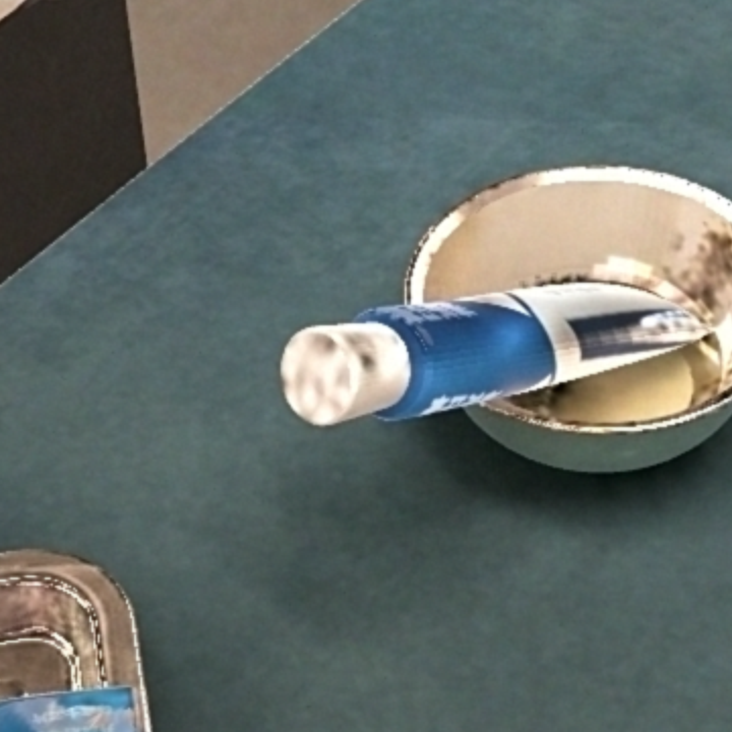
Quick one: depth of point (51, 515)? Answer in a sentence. In camera coordinates, point (51, 515) has a depth of 776 mm.
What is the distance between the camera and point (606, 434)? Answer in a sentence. From where the picture was taken, point (606, 434) is about 733 mm away.
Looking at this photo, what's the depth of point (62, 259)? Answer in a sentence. The camera sees point (62, 259) at a depth of 866 mm.
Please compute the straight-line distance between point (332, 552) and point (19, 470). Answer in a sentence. In the real scene, point (332, 552) and point (19, 470) are separated by 113 mm, point to point.
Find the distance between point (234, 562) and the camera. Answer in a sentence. Point (234, 562) appears at a camera distance of 759 mm.
